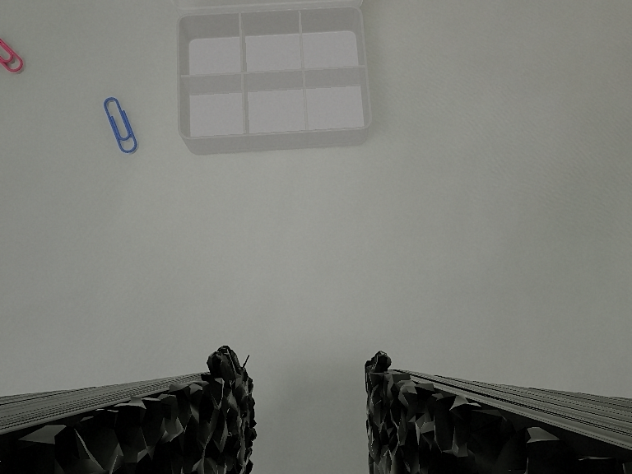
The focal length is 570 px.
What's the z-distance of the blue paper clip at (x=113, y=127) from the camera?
~247 millimeters
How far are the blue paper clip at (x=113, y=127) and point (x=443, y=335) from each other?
~166 millimeters
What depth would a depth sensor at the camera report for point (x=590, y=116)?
~252 millimeters
